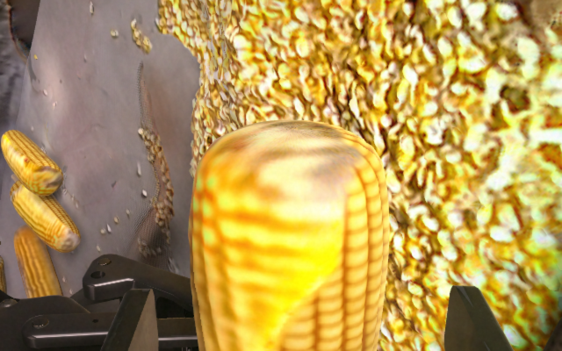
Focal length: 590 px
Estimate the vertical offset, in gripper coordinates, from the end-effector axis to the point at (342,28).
Up 41 mm.
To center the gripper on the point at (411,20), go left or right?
Right.
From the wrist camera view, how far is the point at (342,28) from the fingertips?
223 mm.
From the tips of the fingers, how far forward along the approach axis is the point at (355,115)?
201 mm.
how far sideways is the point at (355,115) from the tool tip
Right 39 mm.
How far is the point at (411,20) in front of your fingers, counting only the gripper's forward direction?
178 mm.
